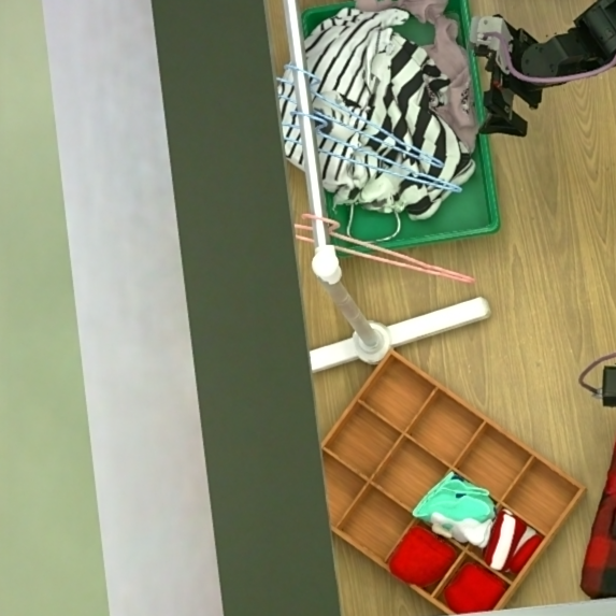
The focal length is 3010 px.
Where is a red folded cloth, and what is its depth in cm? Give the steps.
Position in the image: (437, 559)
Edge pixels: (406, 583), (438, 536)
Apparent size = √((438 - 406)² + (583 - 536)²) = 57 px
Physical size ≈ 8.3 cm
Distance = focal length × physical size / apparent size = 3010 × 8.3 / 57 = 438.3 cm
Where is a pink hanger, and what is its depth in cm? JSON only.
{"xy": [473, 281], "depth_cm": 400.8}
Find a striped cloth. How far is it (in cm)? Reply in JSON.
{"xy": [356, 42], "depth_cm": 431.3}
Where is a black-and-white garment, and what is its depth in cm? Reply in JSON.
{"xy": [368, 199], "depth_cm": 435.0}
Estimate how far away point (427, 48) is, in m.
4.35
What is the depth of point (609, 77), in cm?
439.2
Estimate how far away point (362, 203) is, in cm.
435.3
